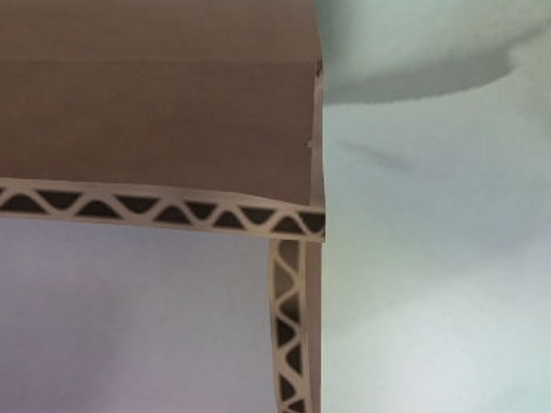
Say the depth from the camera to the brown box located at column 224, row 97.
about 13.4 centimetres
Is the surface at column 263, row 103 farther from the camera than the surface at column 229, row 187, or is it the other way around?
the surface at column 263, row 103
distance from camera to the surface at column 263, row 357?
about 17.6 centimetres
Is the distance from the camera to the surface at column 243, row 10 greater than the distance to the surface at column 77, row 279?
yes
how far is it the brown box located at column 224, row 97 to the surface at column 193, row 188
about 3.0 centimetres
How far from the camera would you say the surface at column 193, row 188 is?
about 10.6 centimetres
